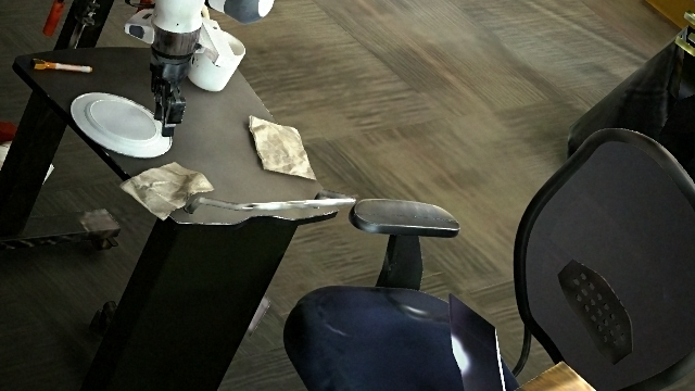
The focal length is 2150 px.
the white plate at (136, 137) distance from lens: 3.78 m
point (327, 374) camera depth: 3.93 m
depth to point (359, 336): 4.03 m
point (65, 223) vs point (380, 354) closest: point (380, 354)
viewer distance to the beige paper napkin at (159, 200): 3.66 m
